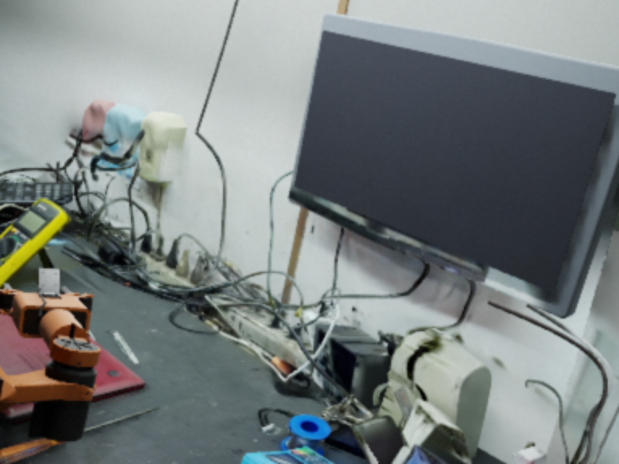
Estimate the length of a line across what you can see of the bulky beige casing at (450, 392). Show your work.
Real size ≈ 14.0 cm
Edge pixels: (389, 381), (487, 400)
Size in pixels = √((487 − 389)² + (400 − 381)²) = 100 px
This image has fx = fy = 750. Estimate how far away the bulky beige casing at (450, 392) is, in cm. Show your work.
Depth = focal length × real size ÷ size in pixels = 750 × 14.0 ÷ 100 = 105.0 cm
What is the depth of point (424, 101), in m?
1.04
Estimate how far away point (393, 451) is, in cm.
103.0
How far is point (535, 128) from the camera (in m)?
0.93
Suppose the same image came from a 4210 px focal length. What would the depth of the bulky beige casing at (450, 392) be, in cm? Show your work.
Depth = focal length × real size ÷ size in pixels = 4210 × 14.0 ÷ 100 = 589.4 cm
